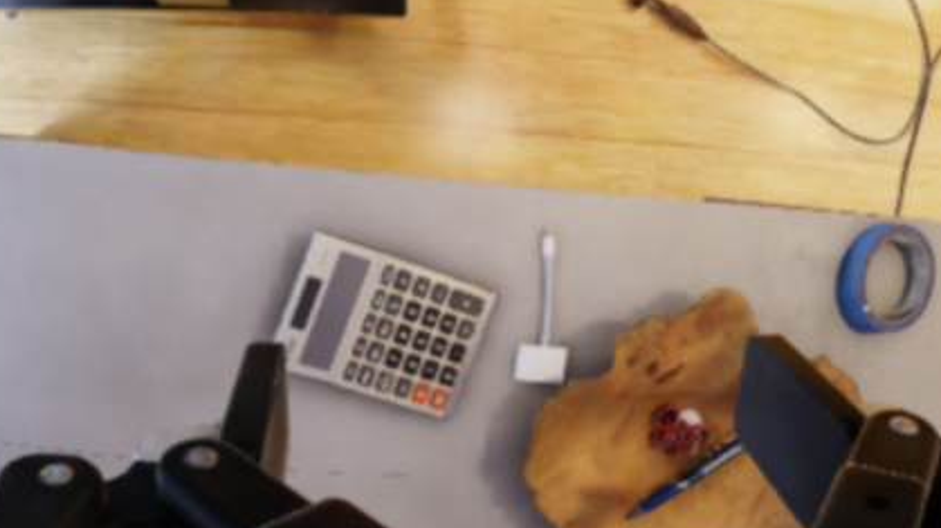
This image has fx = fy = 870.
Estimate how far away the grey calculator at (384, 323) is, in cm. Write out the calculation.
Physical size ≈ 10.0 cm
Endpoints: (360, 392), (407, 260)
Size in the image = √((407 - 360)² + (392 - 260)²) = 140 px
Depth = focal length × physical size / size in the image = 870 × 10.0 / 140 = 62.1 cm
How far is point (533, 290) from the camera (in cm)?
63.1
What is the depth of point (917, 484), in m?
0.087
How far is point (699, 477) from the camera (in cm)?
62.6
